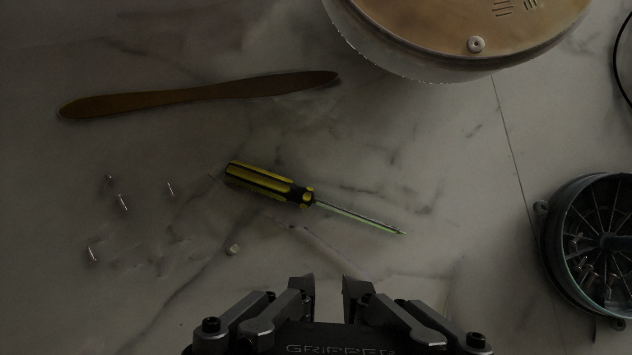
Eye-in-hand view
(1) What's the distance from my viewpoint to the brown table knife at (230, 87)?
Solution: 31.5 cm
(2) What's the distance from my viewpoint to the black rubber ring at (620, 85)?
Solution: 33.0 cm
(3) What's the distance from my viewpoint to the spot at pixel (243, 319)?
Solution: 12.9 cm
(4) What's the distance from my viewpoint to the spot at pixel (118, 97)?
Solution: 30.9 cm
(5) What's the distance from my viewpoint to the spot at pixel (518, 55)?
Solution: 23.4 cm
